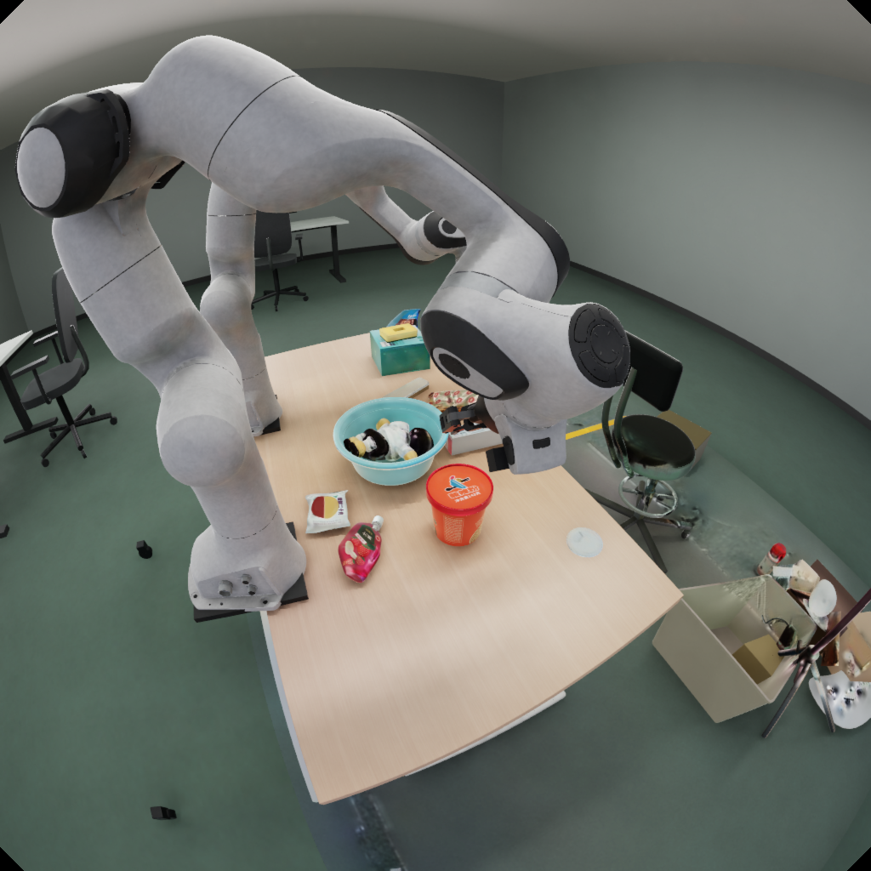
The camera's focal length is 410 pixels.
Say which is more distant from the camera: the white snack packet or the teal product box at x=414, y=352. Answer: teal product box
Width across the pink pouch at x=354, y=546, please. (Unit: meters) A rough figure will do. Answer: 0.07
